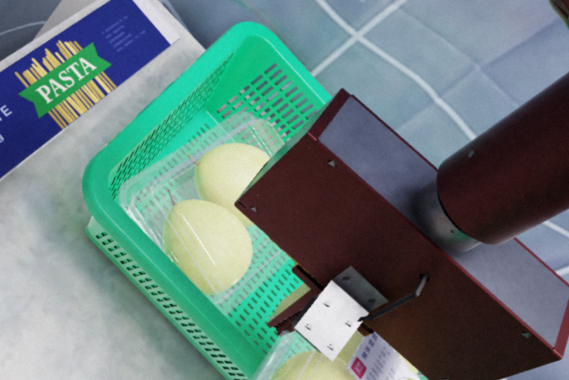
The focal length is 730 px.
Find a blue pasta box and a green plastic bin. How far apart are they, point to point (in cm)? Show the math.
Blue pasta box: pixel (46, 97), depth ≈ 60.4 cm
Green plastic bin: pixel (181, 110), depth ≈ 60.9 cm
Gap across the image ≈ 11.2 cm
Depth gap = 60.9 - 60.4 = 0.5 cm
Distance = √(gap across the image² + depth gap²) = √(11.2² + 0.5²) = 11.2 cm
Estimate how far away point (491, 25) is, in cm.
58.4
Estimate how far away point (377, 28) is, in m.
0.629
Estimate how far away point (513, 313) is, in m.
0.347
